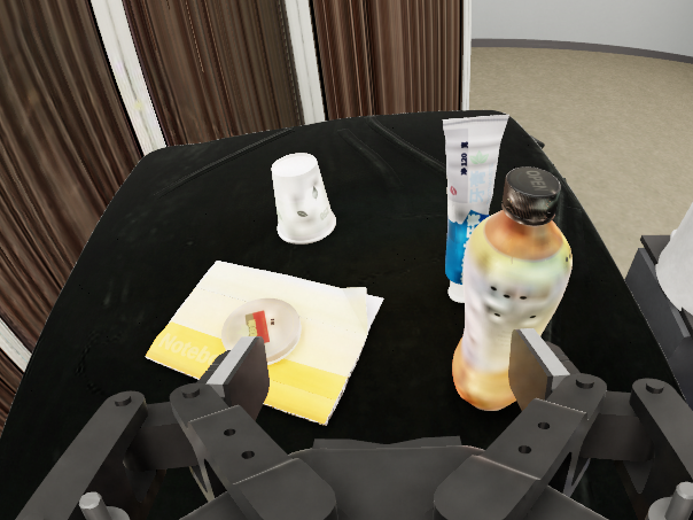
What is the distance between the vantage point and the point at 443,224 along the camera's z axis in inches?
20.69

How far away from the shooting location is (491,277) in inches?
9.31

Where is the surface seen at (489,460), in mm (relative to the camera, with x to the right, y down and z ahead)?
(24, 33, 65)

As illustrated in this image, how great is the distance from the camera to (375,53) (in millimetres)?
1128

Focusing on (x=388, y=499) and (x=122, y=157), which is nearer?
(x=388, y=499)

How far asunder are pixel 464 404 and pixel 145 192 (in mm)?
595

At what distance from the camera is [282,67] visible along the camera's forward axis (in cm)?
103.6

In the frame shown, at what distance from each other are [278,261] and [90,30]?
0.575 meters

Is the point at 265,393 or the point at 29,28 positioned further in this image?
the point at 29,28

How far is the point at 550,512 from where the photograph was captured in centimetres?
5.9

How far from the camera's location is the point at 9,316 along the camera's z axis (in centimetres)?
78.5

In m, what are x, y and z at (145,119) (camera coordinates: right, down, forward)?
(-0.398, -0.278, 0.781)

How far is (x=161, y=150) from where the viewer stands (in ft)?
2.586

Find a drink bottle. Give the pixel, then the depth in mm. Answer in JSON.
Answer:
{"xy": [496, 258], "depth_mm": 234}

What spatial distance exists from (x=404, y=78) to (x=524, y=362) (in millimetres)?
1226

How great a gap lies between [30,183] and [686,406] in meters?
0.949

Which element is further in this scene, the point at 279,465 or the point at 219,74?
the point at 219,74

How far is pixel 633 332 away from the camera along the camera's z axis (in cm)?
37.4
